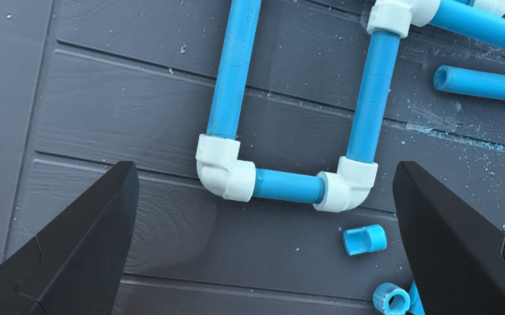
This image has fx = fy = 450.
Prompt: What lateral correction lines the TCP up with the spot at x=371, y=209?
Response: Right by 9.8 centimeters

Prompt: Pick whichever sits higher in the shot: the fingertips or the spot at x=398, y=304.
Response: The fingertips

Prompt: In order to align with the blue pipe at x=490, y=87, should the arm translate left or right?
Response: Right

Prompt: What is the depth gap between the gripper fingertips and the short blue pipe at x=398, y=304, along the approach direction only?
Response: 12.1 centimeters

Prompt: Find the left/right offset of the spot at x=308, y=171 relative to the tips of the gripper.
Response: Right by 4.2 centimeters

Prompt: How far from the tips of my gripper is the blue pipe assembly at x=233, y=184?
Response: 19.1 centimeters

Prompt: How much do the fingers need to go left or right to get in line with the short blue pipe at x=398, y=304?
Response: Right by 12.1 centimeters

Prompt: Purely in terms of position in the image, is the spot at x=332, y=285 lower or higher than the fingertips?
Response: Lower

